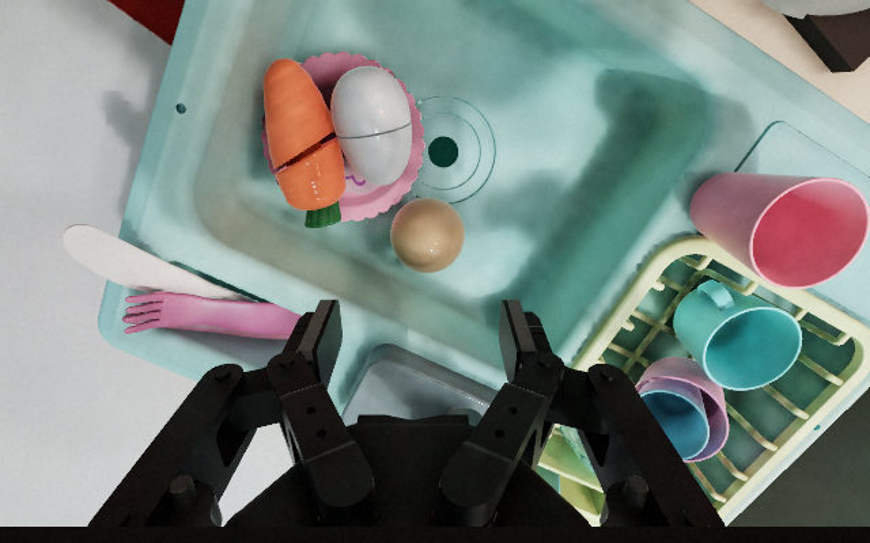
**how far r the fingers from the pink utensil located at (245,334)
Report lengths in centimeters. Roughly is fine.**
13 cm

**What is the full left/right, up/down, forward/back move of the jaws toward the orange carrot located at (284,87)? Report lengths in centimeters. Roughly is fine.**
left 7 cm, up 8 cm, forward 8 cm

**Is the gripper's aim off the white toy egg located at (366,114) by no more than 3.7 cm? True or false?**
false

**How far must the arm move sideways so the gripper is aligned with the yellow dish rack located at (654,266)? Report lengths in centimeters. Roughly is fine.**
right 11 cm

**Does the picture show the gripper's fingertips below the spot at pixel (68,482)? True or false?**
false

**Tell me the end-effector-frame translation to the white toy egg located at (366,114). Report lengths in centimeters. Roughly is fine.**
left 3 cm, up 7 cm, forward 7 cm

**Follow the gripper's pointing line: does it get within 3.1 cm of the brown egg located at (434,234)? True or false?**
true

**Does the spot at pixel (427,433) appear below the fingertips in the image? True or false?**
true

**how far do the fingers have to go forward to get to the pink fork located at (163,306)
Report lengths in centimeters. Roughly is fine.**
4 cm

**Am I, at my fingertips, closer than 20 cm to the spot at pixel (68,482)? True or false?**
false

